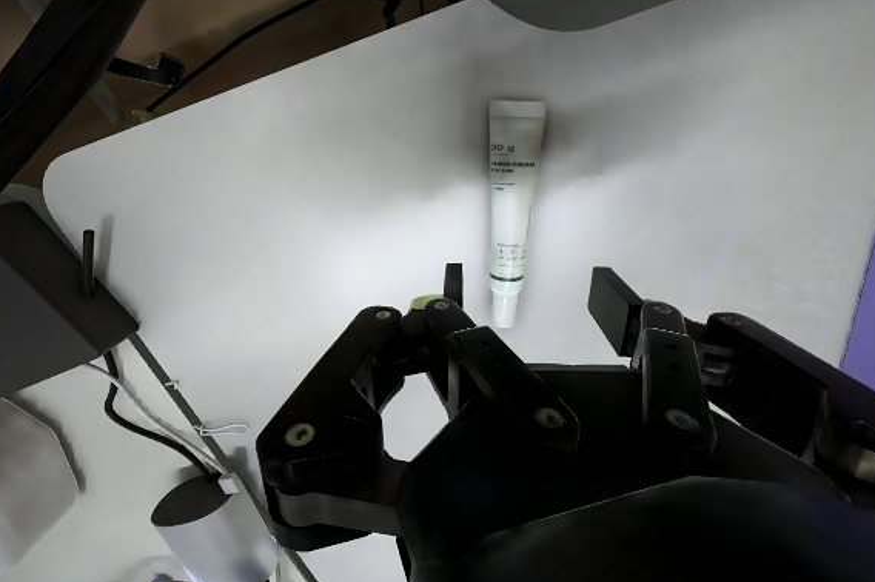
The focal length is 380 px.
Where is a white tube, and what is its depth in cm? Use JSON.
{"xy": [515, 185], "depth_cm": 22.8}
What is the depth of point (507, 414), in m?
0.077
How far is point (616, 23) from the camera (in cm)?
21.2
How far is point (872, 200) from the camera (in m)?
0.246
